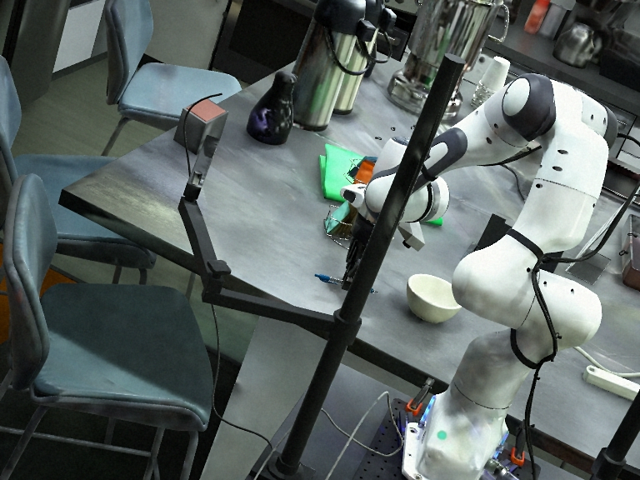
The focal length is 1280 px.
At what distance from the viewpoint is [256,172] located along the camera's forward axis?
313.8 cm

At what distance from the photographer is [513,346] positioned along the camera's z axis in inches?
84.19

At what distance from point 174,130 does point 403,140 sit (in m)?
0.84

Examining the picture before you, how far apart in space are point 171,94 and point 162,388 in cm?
169.2

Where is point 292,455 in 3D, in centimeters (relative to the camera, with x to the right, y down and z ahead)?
(-4.5, 35.6, 210.6)

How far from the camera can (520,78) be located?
216.7cm

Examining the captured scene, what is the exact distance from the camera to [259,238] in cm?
284.4

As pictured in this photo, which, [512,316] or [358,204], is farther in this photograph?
[358,204]

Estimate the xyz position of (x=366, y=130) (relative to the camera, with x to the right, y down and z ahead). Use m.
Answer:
(0.131, -0.311, 3.616)

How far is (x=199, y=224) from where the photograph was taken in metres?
2.05

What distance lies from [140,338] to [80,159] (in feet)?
2.60

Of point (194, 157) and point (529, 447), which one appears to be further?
point (194, 157)

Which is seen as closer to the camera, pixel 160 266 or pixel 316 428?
pixel 316 428

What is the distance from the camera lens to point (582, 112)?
7.097 feet

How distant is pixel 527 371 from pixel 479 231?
1144 mm

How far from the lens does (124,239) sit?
3277 millimetres

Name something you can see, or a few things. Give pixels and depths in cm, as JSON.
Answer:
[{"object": "white bowl", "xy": [428, 294], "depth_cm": 282.8}, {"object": "seat", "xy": [142, 382], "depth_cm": 288.4}, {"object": "steel airpot", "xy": [332, 44], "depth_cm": 335.9}, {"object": "black jug", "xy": [270, 118], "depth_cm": 326.3}]

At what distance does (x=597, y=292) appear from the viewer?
318.5 centimetres
